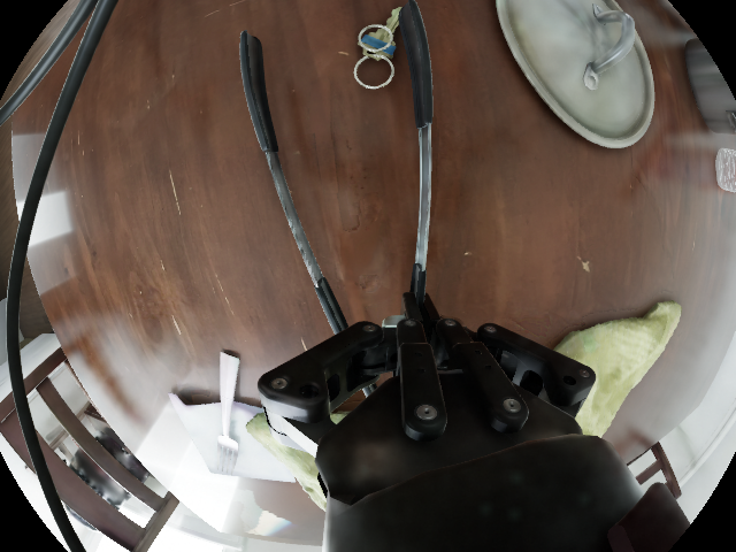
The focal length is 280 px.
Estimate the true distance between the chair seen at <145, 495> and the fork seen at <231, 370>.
Best guess: 533 millimeters.

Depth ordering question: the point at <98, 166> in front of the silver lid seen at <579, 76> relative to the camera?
no

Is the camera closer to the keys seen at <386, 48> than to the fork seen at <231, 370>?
yes

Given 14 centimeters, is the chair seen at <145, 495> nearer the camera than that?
no

